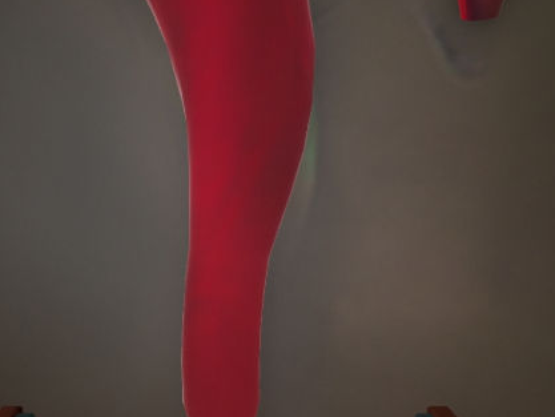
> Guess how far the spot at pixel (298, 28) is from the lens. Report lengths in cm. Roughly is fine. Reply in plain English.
From the lens, the spot at pixel (298, 28) is about 20 centimeters away.
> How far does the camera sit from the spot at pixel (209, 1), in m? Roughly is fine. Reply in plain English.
Seen from the camera, the spot at pixel (209, 1) lies at a depth of 0.18 meters.
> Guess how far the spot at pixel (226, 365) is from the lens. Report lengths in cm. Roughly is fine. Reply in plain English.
From the viewpoint of this photo, the spot at pixel (226, 365) is 23 centimeters away.
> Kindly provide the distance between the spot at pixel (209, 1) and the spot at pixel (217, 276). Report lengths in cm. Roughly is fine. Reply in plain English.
The real-world distance between the spot at pixel (209, 1) and the spot at pixel (217, 276) is approximately 13 centimeters.
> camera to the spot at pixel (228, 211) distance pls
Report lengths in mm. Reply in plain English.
Along the camera's viewing axis, the spot at pixel (228, 211) is 209 millimeters out.
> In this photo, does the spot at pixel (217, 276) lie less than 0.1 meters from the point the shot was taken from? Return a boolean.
False
